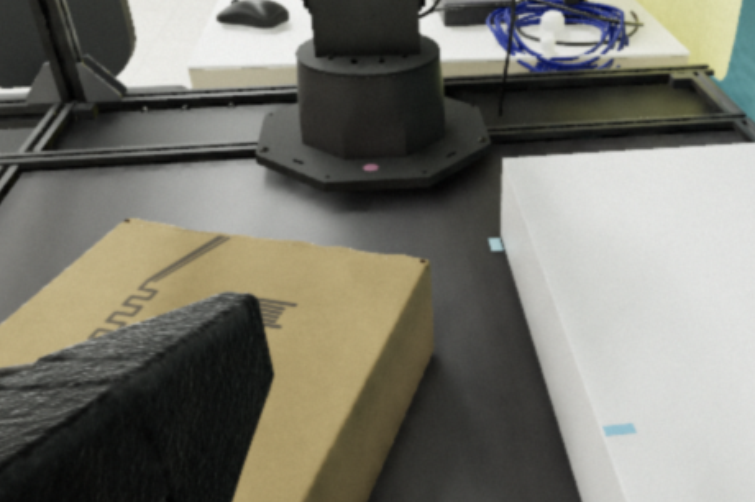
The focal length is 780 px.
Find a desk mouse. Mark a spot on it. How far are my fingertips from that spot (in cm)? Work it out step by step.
Where the fingertips would meet: at (531, 334), depth ≈ 7.9 cm
Desk mouse: at (271, 15), depth ≈ 114.7 cm
Ahead = object depth - fingertip depth = 114.7 - 7.9 = 106.8 cm
Right of the fingertips ≈ -30.5 cm
Down from the fingertips ≈ -40.8 cm
Distance = √(ahead² + right² + down²) = √(106.8² + (-30.5)² + (-40.8)²) = 118.3 cm
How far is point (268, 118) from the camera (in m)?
0.727
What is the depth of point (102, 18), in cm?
136.9
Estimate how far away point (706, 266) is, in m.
0.448
